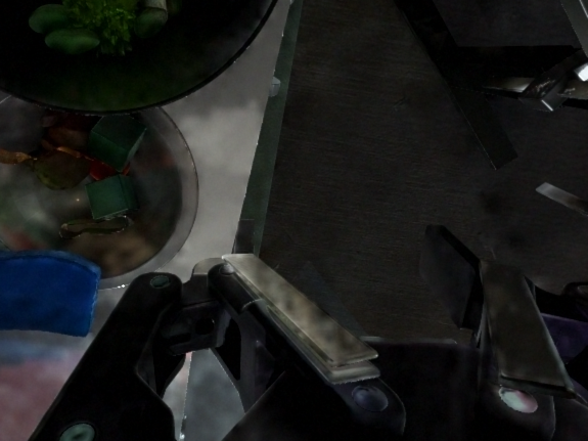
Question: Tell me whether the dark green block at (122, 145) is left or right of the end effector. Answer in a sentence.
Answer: For alignment with the dark green block at (122, 145), the direction of travel is left.

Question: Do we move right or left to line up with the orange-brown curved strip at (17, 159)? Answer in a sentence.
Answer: To center on the orange-brown curved strip at (17, 159), the arm must translate left.

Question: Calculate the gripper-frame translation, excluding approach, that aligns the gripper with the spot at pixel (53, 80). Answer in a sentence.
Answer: To center the spot at pixel (53, 80) on the tool axis, the gripper moves 13.0 cm left and 5.8 cm up.

